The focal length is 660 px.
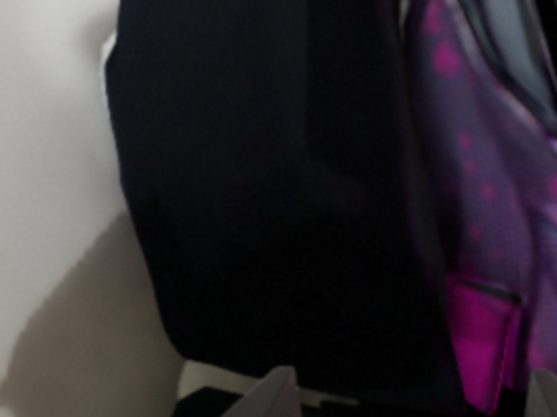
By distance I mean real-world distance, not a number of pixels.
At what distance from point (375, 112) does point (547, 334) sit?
4.14 inches

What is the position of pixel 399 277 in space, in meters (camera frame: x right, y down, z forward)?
(0.044, 0.026, 0.240)

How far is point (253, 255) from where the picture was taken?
300 mm

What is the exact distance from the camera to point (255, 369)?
350 millimetres

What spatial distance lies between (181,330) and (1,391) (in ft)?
0.49

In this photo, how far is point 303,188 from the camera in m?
0.27

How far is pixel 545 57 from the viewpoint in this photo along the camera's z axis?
0.23m

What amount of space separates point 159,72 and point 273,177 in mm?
113

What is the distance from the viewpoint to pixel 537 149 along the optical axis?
218 mm

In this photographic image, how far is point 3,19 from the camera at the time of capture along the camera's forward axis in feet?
1.37

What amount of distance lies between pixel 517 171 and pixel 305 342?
0.415 ft

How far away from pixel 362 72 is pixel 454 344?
0.11 meters

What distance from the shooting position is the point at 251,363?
347 millimetres

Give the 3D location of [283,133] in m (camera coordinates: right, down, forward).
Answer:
(0.002, -0.031, 0.270)

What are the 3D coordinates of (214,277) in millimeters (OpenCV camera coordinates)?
(-33, 35, 333)

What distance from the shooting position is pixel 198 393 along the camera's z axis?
41.5cm

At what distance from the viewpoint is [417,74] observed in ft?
0.81
